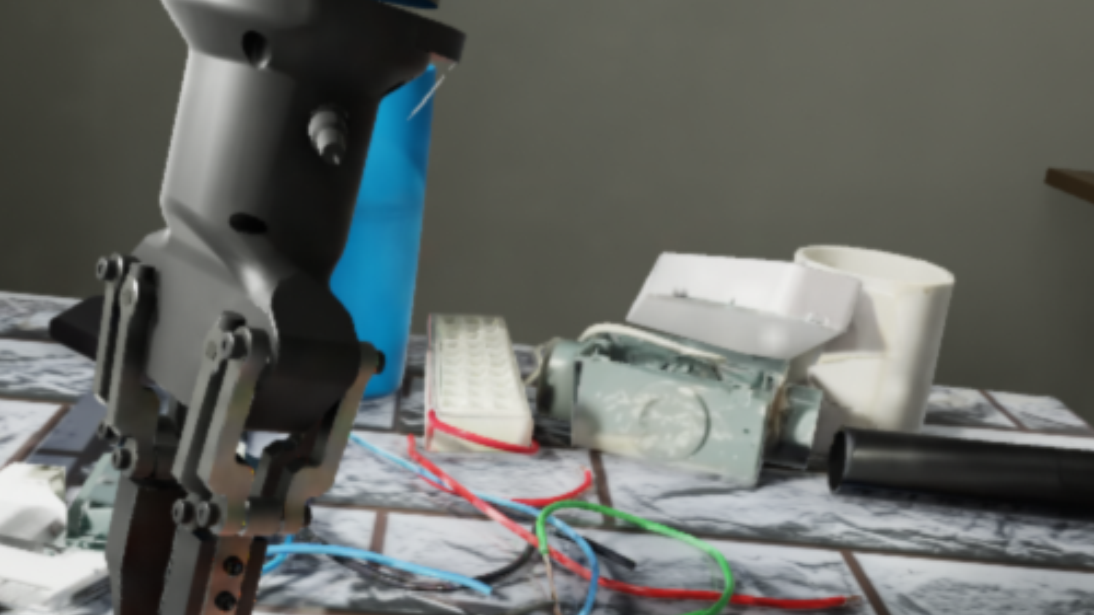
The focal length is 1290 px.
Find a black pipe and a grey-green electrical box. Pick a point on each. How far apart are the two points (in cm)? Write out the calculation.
Black pipe: pixel (1007, 471), depth ~ 58.2 cm
Grey-green electrical box: pixel (718, 425), depth ~ 59.9 cm
Gap across the image ~ 13.0 cm
Depth gap = 59.9 - 58.2 = 1.7 cm
Straight-line distance = sqrt(gap across the image**2 + depth gap**2) = sqrt(13.0**2 + 1.7**2) = 13.1 cm
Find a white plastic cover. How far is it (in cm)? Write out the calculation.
Position in the image: (731, 311)
Edges: (647, 276), (846, 328)
Span in the image = sqrt((846 - 647)**2 + (328 - 276)**2) = 206 px
Actual span ~ 10.2 cm
Distance from the camera = focal length * actual span / span in the image = 1290 * 10.2 / 206 = 63.9 cm
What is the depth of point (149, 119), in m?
2.112
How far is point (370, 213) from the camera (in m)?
0.617
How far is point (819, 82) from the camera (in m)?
2.105
